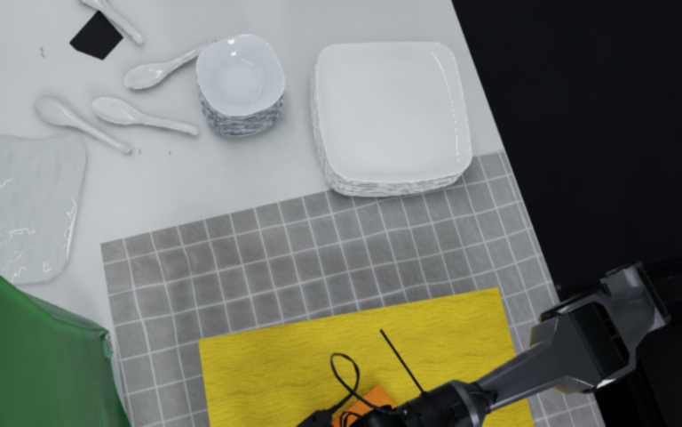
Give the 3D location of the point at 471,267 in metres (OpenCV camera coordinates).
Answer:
(0.207, 0.085, 1.138)

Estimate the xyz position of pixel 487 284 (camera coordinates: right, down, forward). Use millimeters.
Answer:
(233, 112, 1134)

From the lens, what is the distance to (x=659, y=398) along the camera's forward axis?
1166mm

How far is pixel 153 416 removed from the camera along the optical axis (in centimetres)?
99.3

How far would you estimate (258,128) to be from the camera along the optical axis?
111.2 cm

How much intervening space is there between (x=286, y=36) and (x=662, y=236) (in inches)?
54.39

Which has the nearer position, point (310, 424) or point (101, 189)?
point (310, 424)

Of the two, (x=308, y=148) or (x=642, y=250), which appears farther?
(x=642, y=250)

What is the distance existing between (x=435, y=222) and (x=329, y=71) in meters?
0.293

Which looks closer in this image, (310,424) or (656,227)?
(310,424)

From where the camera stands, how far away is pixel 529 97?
213.9 cm

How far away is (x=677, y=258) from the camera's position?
4.013 ft

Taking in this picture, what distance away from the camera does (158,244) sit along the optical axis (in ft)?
3.500

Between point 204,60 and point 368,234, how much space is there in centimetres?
36.4

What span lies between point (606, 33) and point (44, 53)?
5.754 feet

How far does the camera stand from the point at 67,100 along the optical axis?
111.2cm

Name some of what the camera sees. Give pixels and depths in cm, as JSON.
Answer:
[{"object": "spoon", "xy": [104, 9], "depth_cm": 116.4}, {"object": "plate", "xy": [416, 128], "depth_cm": 112.5}, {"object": "bowl", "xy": [246, 61], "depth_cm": 110.3}]

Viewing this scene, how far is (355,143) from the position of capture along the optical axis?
110.2 cm
